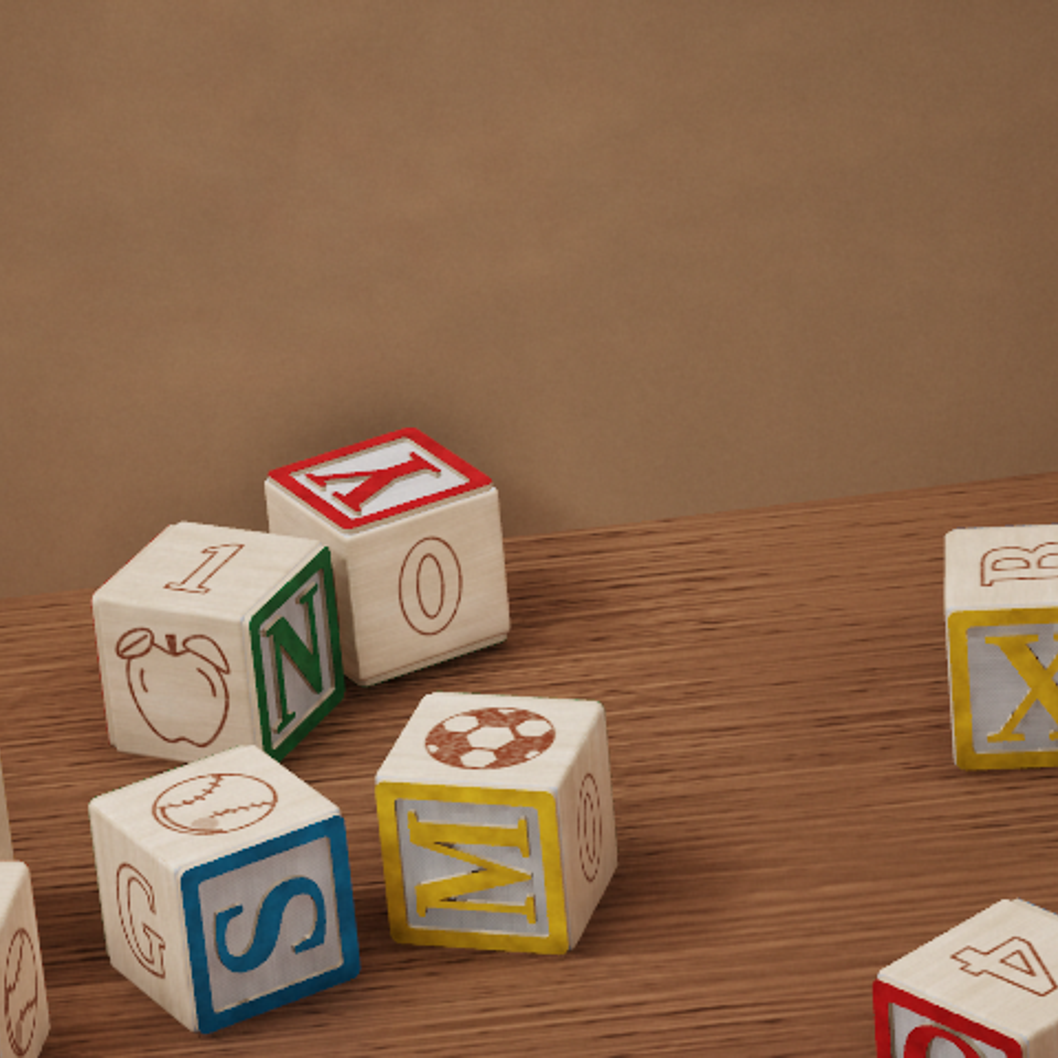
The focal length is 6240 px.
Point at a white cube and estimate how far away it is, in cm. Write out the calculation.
Location: (256, 629)
Edge pixels: (97, 656), (339, 630)
Apparent size = √((339 − 97)² + (656 − 630)²) = 243 px
Actual size ≈ 4.1 cm
Depth = focal length × actual size / apparent size = 6240 × 4.1 / 243 = 105.3 cm
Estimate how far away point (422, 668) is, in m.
1.05
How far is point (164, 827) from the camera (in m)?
0.95
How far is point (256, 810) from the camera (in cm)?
95.2
